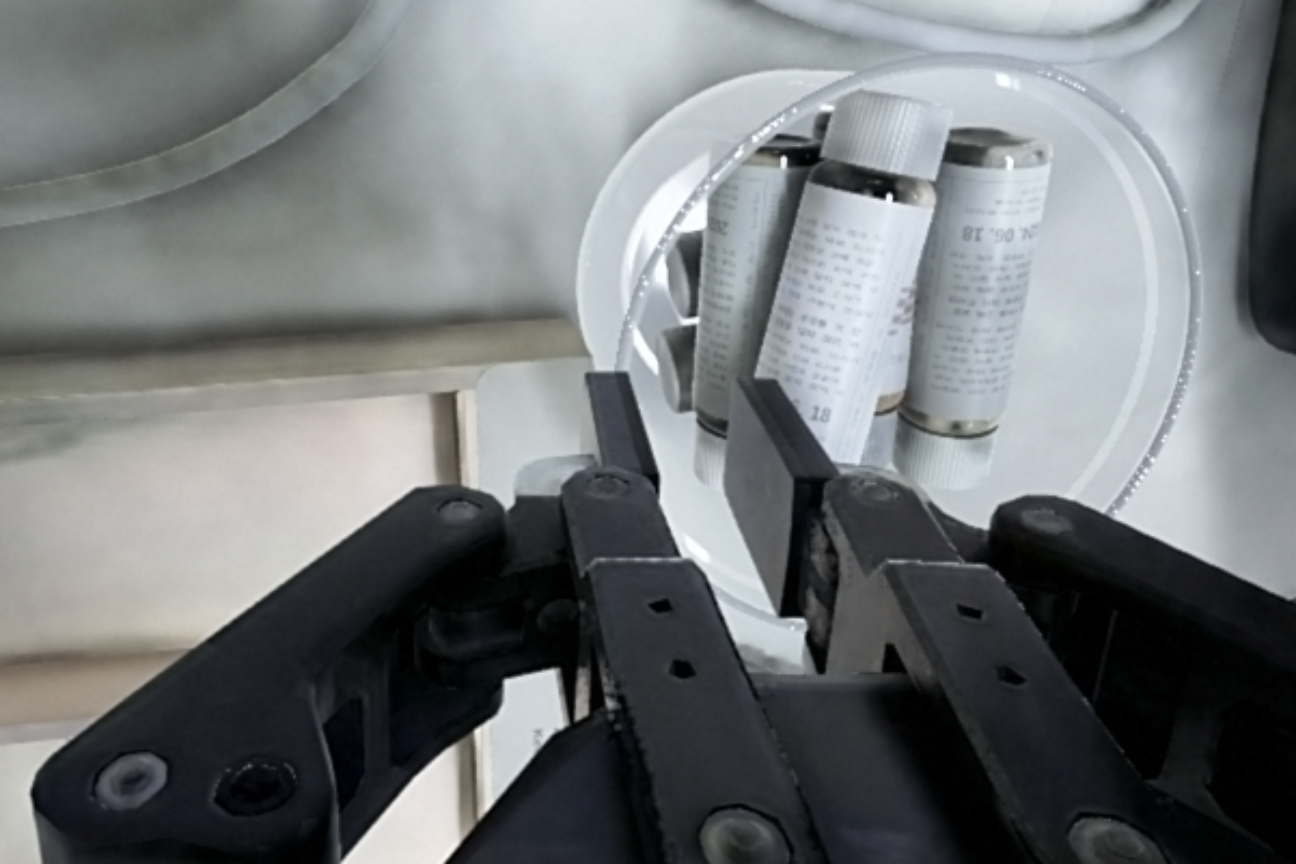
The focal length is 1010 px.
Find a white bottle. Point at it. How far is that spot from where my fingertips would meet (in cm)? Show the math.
Where the fingertips would meet: pixel (675, 427), depth ≈ 16.9 cm
White bottle: pixel (820, 304), depth ≈ 18.8 cm
Ahead = object depth − fingertip depth = 18.8 − 16.9 = 1.9 cm
Right of the fingertips ≈ 3.1 cm
Down from the fingertips ≈ -2.1 cm
Straight-line distance = √(ahead² + right² + down²) = √(1.9² + 3.1² + (-2.1)²) = 4.2 cm
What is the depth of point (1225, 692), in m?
0.099
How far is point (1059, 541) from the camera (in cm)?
11.3
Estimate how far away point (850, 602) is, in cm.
11.2
